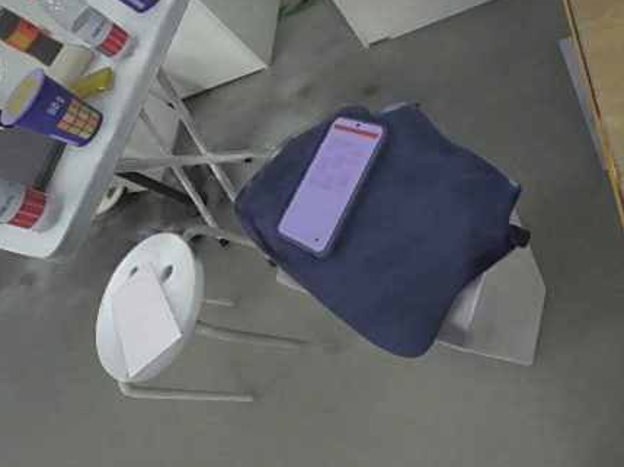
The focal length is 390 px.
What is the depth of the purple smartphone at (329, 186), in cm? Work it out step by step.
Real size ≈ 15.9 cm
Edges: (300, 246), (363, 120)
Apparent size = sqrt((363 - 300)^2 + (246 - 120)^2) = 141 px
Depth = focal length * real size / apparent size = 390 * 15.9 / 141 = 44.0 cm
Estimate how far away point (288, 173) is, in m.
0.490
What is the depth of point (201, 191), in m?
1.609
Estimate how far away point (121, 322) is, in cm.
83.8
